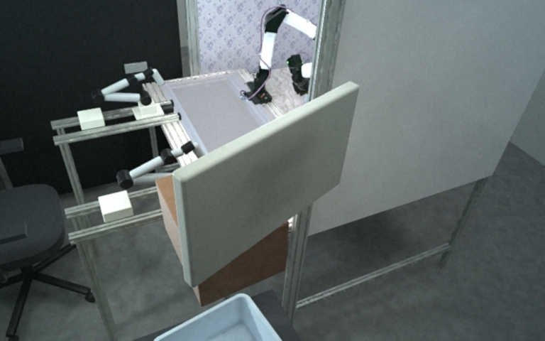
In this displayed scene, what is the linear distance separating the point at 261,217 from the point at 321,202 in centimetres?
60.7

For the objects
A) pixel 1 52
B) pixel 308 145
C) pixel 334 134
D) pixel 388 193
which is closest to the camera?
pixel 308 145

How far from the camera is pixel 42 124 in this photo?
7.808 ft

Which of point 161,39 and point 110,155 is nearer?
point 161,39

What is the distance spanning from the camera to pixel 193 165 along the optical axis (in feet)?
2.577

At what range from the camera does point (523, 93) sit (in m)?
1.740

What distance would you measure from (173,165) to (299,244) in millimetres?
1350

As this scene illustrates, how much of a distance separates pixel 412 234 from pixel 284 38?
1.420 metres

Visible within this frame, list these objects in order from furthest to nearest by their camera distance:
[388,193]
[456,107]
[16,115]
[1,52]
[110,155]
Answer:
[110,155] > [16,115] > [1,52] > [388,193] > [456,107]

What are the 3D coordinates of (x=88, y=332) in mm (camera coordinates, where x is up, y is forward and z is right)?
(-768, 2074, -876)

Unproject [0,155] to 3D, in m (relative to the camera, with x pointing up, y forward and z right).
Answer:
(0.080, 2.386, -1.489)

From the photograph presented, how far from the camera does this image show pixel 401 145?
1.595 metres

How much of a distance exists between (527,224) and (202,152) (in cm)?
229.0

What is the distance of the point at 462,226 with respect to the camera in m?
2.267

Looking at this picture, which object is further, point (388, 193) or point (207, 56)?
point (207, 56)

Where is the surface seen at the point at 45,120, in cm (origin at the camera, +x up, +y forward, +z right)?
(27.2, 237.0, -123.6)

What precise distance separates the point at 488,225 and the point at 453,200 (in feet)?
0.889

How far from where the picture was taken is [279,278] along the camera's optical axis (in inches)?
93.43

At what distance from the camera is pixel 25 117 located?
91.24 inches

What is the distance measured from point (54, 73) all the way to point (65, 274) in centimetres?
105.3

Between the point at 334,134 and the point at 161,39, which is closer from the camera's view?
the point at 334,134

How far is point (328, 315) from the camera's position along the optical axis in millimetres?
2220

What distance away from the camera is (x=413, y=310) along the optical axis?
227.1 cm
